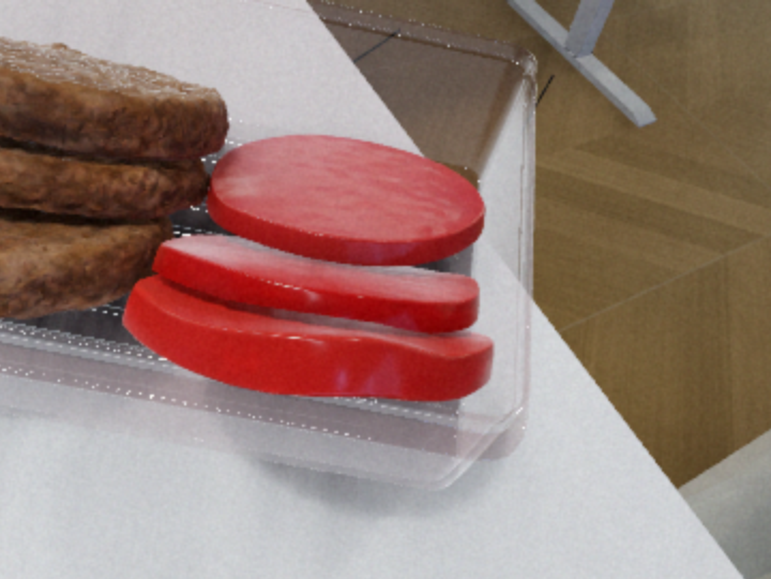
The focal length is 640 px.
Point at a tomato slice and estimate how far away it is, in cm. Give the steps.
Location: (392, 211)
Edge pixels: (210, 178), (483, 224)
Apparent size = sqrt((483 - 210)**2 + (224 - 178)**2) = 277 px
Physical size ~ 8.0 cm
Distance = focal length * physical size / apparent size = 640 * 8.0 / 277 = 18.5 cm
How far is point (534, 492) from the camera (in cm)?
17.7
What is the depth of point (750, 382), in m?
1.246
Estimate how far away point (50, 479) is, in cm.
15.9
